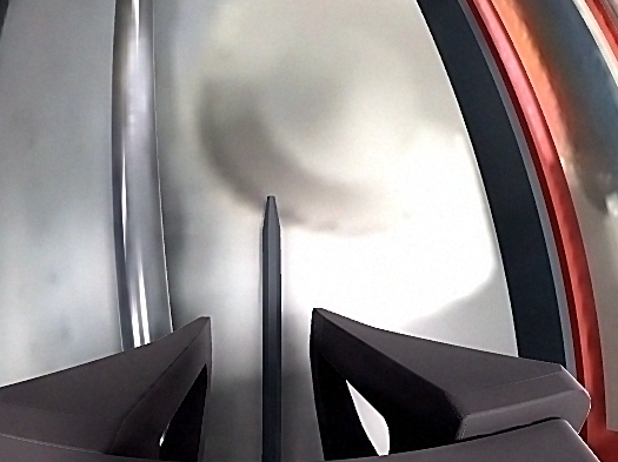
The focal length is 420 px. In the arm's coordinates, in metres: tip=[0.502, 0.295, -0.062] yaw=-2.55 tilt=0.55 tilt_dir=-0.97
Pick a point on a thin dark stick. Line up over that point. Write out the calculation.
Thin dark stick: at (276, 409)
Spot straight below the gripper: (258, 331)
Error right in the image: about 0.006 m
Error up in the image: about -0.027 m
Image right, in the arm's axes = (cos(yaw), sin(yaw)) = (cos(-2.55), sin(-2.55)) = (-0.830, -0.558)
Image up, in the arm's axes = (-sin(yaw), cos(yaw)) = (0.558, -0.830)
Move = error right * image right + error up * image up = 0.006 * (-0.830, -0.558) + (-0.027) * (0.558, -0.830) = (-0.020, 0.019) m
Target = tip + move = (0.502, 0.295) + (-0.020, 0.019) = (0.482, 0.314) m
Distance to move = sqrt((-0.020)^2 + 0.019^2) = 0.028 m
Lined up before the move (within 0.02 m)? 0.028 >= 0.02, so no
